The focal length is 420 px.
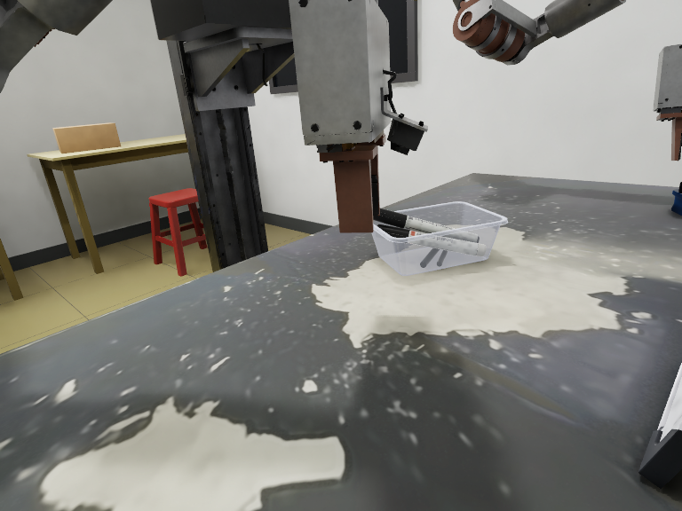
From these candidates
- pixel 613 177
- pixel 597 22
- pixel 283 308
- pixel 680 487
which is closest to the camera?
pixel 680 487

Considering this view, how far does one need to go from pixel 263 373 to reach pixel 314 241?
34.0 centimetres

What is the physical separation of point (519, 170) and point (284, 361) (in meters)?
1.88

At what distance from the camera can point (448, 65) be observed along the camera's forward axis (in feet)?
6.66

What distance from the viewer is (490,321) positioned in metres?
0.41

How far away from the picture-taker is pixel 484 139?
2.02 meters

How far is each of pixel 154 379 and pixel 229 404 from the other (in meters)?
0.09

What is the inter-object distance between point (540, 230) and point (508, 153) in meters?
1.47

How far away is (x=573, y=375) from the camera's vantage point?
0.33m

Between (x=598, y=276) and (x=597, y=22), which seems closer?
(x=598, y=276)

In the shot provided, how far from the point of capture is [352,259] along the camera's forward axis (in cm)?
59.2

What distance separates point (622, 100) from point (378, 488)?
1.88 m

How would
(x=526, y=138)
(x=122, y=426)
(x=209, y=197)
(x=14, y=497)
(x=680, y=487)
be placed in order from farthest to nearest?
(x=526, y=138) > (x=209, y=197) > (x=122, y=426) > (x=14, y=497) > (x=680, y=487)

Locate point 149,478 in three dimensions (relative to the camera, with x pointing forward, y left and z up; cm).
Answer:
(26.7, 12.3, -14.3)

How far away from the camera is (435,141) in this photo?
2.21 m

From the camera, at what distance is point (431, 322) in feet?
1.37

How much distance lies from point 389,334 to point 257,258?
288 mm

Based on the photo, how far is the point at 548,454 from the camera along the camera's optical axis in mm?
262

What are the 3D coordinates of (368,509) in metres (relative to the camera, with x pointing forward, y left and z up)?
(0.236, -0.015, -0.144)

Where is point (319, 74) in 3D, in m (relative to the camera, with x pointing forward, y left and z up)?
(0.247, 0.013, 0.107)

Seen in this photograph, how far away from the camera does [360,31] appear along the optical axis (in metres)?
0.23

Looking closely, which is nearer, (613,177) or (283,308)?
(283,308)

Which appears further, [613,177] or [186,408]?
[613,177]
